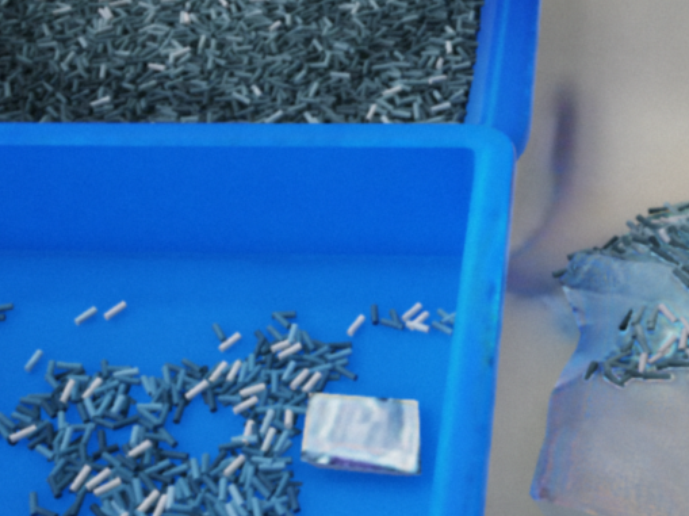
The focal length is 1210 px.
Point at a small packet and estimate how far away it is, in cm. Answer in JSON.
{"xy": [367, 430], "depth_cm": 39.2}
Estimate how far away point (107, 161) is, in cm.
44.9
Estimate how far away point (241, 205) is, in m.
0.455
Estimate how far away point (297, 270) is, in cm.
46.3
